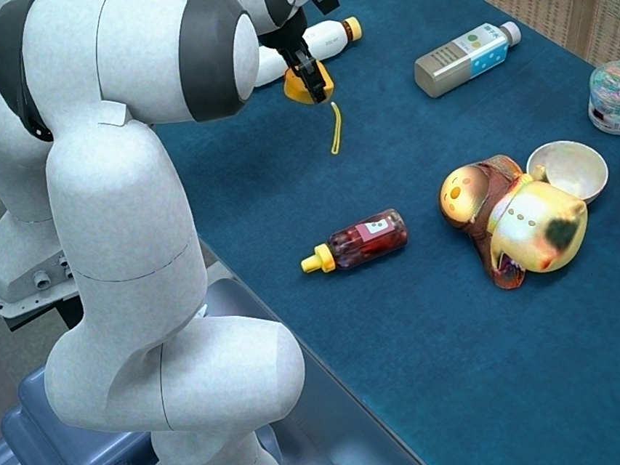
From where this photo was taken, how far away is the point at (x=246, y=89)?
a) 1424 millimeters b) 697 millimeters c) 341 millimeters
b
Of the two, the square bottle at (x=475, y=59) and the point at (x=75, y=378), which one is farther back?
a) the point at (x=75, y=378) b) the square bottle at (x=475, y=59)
b
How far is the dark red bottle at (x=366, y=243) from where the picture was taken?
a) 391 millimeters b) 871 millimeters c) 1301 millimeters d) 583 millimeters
c
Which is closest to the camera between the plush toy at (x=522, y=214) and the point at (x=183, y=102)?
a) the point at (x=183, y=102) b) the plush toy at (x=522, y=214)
a
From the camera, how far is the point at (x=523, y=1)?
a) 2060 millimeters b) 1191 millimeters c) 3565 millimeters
a
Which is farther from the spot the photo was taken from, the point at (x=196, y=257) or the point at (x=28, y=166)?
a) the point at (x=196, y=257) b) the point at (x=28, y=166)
b
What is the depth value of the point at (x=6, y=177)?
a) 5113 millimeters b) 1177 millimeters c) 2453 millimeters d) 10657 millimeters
b
